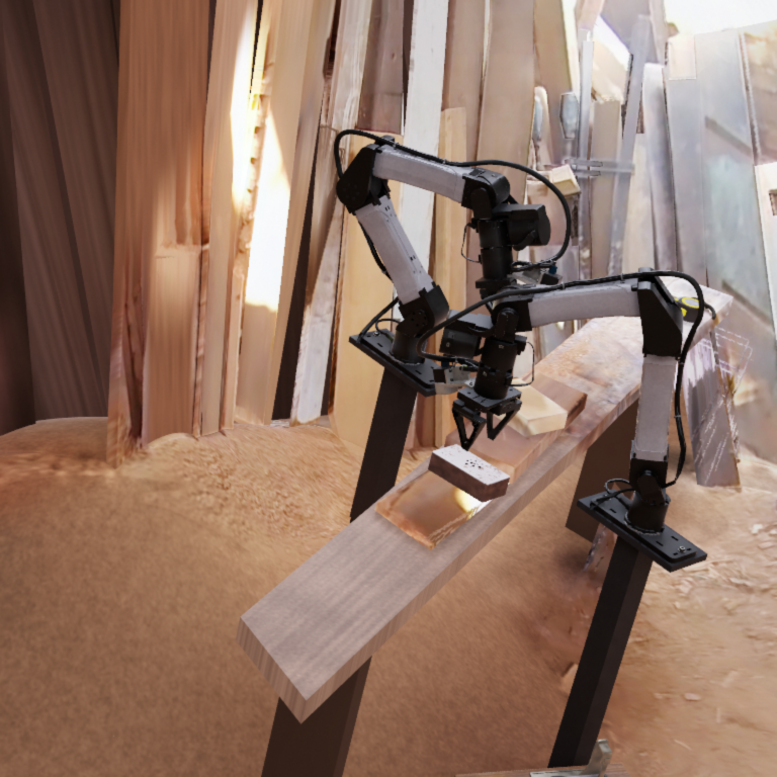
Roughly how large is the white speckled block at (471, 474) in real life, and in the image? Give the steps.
Actual size ≈ 14.4 cm
Endpoints: (432, 451), (504, 494)
Size in pixels = sqrt((504 - 432)^2 + (494 - 451)^2) = 84 px
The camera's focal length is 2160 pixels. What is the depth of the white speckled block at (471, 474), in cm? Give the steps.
Depth = focal length * actual size / size in pixels = 2160 * 14.4 / 84 = 370.3 cm
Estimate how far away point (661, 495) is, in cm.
361.7
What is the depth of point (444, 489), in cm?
365.8
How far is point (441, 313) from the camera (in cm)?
399.1
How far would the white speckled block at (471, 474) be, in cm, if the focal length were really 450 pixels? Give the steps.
Depth = focal length * actual size / size in pixels = 450 * 14.4 / 84 = 77.1 cm
